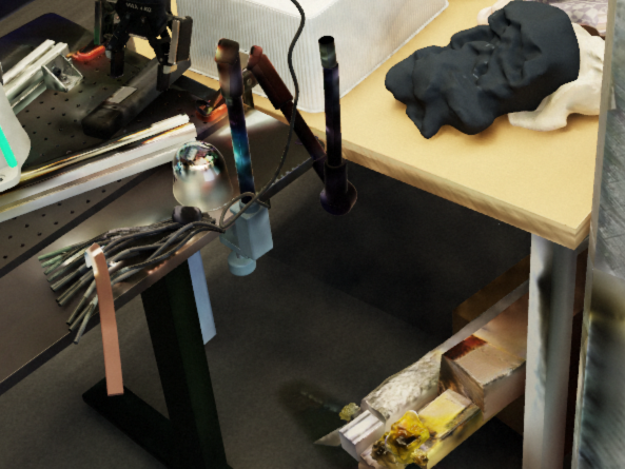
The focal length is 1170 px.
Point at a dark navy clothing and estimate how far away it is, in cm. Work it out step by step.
Pixel: (459, 81)
Opposite edges: (406, 115), (573, 29)
Size in the image = √((573 - 406)² + (115 - 29)²) = 188 px
Real size ≈ 26.3 cm
Distance = focal length × real size / size in the image = 1170 × 26.3 / 188 = 163.7 cm
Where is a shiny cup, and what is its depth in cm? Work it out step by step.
Pixel: (210, 174)
Opposite edges: (172, 176), (228, 176)
Size in the image = 228 - 172 = 56 px
Real size ≈ 6.9 cm
Distance = focal length × real size / size in the image = 1170 × 6.9 / 56 = 144.2 cm
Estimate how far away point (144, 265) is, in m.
1.338
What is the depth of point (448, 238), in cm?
258.6
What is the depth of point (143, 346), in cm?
242.4
